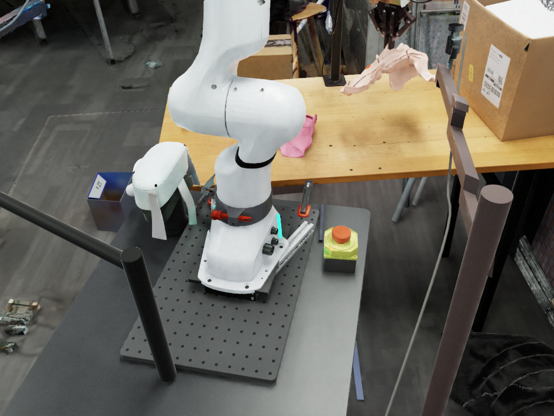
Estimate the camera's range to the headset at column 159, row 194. 108.0 centimetres
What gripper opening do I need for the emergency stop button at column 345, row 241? 7.0 centimetres
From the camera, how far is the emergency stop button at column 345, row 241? 108.7 centimetres
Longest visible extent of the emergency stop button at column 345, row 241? 10.6 centimetres
